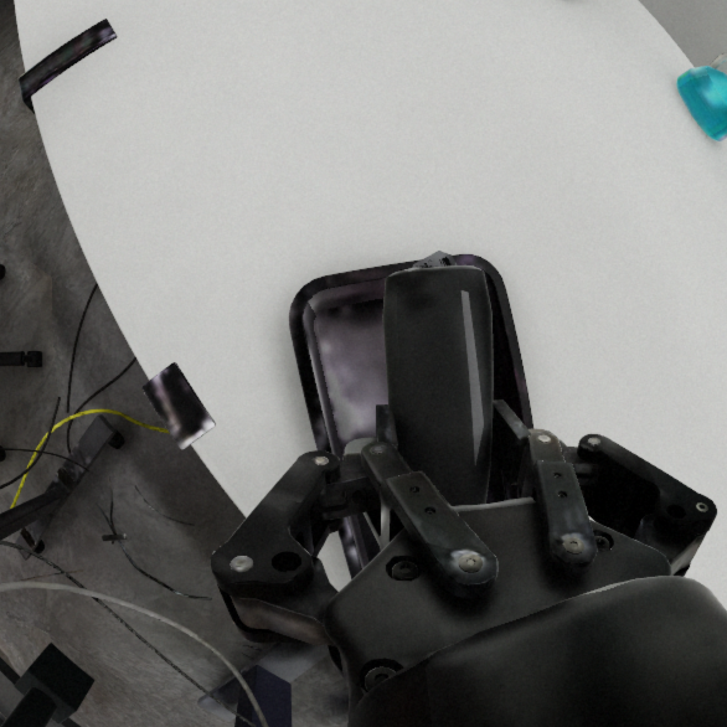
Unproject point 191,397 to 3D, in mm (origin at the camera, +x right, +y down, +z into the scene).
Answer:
(-94, 19, 192)

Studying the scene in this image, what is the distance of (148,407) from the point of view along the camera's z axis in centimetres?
90.2

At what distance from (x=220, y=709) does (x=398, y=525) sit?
1.365 meters

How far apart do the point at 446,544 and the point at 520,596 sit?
20 mm

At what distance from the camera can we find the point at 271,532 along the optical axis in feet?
0.273

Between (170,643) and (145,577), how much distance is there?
0.861 feet

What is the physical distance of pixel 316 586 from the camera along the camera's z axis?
0.074m

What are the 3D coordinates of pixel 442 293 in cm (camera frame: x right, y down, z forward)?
(3.1, -2.7, 14.4)

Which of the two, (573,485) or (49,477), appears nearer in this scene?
(573,485)

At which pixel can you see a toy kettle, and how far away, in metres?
(695, 91), 0.270 metres

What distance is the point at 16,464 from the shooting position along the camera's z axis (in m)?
0.807

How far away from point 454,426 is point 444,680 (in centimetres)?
11.3

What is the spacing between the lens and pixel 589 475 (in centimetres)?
11.3

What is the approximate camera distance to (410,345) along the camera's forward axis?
0.148m

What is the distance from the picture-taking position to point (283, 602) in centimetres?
6.9

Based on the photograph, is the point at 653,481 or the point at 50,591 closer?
the point at 653,481

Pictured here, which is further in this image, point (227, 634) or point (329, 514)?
point (227, 634)

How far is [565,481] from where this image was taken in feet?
0.296
